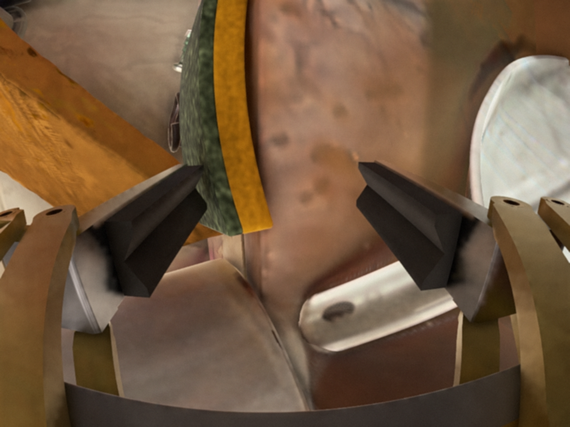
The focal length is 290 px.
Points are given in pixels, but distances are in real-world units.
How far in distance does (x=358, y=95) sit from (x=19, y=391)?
0.16 metres

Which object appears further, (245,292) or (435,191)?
(245,292)

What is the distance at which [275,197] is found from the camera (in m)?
0.14

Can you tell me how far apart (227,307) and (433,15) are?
218mm

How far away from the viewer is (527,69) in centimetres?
17.1

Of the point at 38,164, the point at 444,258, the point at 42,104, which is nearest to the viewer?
the point at 444,258

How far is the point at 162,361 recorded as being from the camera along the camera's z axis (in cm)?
11.9

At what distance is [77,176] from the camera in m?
0.15

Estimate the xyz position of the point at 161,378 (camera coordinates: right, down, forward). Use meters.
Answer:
(-0.058, 0.078, 0.113)

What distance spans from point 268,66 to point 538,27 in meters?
0.31

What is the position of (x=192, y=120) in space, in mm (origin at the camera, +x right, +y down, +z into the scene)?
(-43, -44, 128)

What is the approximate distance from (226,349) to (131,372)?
50 millimetres

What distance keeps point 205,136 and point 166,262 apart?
0.06 m

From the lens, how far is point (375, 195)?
11.2 cm

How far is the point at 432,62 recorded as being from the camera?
15.2cm

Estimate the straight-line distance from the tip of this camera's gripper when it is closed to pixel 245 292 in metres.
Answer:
0.07

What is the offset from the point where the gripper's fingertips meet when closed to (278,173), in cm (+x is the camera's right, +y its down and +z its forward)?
(-0.1, -0.5, 0.7)

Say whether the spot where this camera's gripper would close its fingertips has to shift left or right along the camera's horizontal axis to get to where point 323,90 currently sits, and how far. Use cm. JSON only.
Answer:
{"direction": "right", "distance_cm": 2.0}

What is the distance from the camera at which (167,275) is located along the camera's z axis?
0.609 feet

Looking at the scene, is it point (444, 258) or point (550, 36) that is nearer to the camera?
point (444, 258)

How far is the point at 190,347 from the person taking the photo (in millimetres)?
127

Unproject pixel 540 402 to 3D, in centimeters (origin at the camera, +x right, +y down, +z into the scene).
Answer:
(1.7, 1.2, 1.1)

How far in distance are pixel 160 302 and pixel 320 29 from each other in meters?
0.17

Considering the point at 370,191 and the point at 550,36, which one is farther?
the point at 550,36

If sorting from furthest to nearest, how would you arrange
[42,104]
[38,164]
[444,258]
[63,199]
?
[63,199], [38,164], [42,104], [444,258]

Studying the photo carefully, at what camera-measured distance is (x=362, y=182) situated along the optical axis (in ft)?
0.53

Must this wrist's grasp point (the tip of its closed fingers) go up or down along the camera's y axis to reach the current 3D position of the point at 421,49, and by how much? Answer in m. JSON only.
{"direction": "up", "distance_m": 0.086}
